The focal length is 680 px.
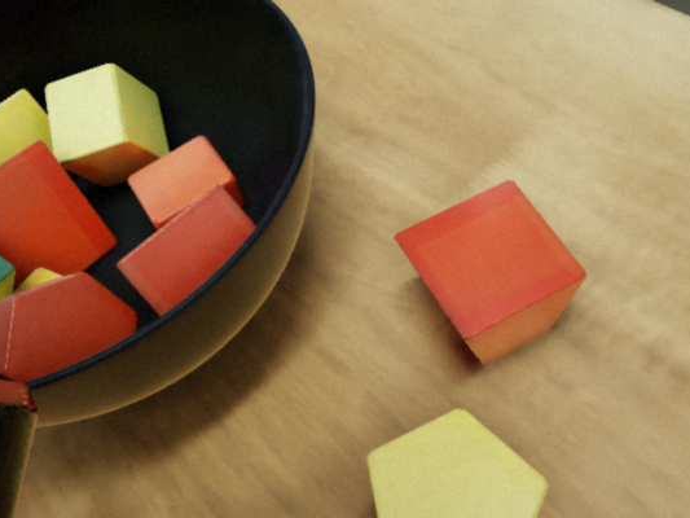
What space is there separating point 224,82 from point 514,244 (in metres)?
0.131

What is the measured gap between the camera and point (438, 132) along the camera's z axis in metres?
0.268

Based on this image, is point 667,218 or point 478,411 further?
point 667,218

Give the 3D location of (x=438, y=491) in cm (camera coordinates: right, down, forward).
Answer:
(2.1, 5.2, 15.2)

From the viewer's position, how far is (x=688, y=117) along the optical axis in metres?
0.255

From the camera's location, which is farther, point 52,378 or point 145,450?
point 145,450

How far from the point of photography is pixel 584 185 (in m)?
0.244

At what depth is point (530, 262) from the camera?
0.193 meters

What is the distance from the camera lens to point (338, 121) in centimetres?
27.9

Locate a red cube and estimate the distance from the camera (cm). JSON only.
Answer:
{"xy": [534, 276], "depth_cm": 19.1}

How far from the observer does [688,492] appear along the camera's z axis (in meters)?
0.183

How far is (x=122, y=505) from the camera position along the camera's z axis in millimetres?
202

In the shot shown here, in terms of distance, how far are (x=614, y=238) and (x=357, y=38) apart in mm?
148

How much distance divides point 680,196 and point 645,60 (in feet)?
0.231

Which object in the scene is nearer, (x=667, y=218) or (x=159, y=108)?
(x=667, y=218)

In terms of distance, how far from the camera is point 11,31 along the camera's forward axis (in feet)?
0.841

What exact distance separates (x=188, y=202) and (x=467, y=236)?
98 millimetres

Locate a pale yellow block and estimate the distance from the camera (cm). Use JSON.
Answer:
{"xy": [109, 121], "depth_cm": 24.2}

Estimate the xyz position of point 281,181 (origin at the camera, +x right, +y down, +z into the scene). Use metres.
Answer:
(-0.023, -0.028, 0.242)
